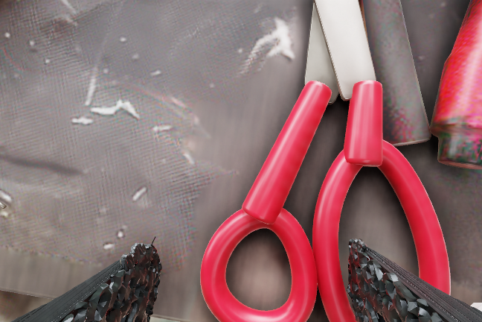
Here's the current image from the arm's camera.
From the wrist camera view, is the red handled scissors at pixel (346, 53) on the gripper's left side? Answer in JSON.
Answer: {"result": false}
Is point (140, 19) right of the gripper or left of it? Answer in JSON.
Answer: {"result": "left"}
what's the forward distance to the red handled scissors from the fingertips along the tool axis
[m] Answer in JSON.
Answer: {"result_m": 0.034}
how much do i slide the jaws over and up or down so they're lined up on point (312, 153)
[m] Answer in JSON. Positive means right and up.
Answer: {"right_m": 0.024, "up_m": 0.030}
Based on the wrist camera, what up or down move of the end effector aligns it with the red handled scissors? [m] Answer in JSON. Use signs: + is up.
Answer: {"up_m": 0.066}
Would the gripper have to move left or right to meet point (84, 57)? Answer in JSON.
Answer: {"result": "left"}
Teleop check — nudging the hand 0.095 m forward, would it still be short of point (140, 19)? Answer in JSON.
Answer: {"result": false}
